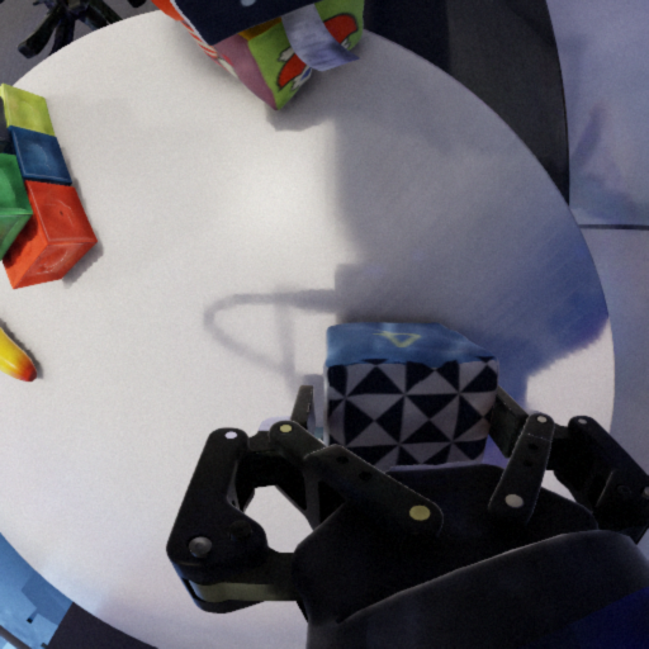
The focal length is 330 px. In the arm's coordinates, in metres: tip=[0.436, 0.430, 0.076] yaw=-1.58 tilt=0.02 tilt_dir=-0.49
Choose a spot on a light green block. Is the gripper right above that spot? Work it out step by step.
Light green block: at (25, 104)
Going straight down, the gripper lands at: (384, 359)
Offset right in the image ≈ -0.279 m
Offset up in the image ≈ 0.213 m
Image right, in the arm's axes = (cos(yaw), sin(yaw)) = (cos(-1.58), sin(-1.58)) = (-0.009, -1.000)
Image up, in the arm's axes = (-sin(yaw), cos(yaw)) = (1.000, -0.009)
Move = offset right * image right + offset up * image up = -0.279 * (-0.009, -1.000) + 0.213 * (1.000, -0.009) = (0.216, 0.277) m
New position = tip + move = (0.436, 0.430) + (0.216, 0.277) = (0.652, 0.707) m
Length of the move = sqrt(0.216^2 + 0.277^2) = 0.351 m
Lined up (within 0.02 m)? 0.351 >= 0.02, so no
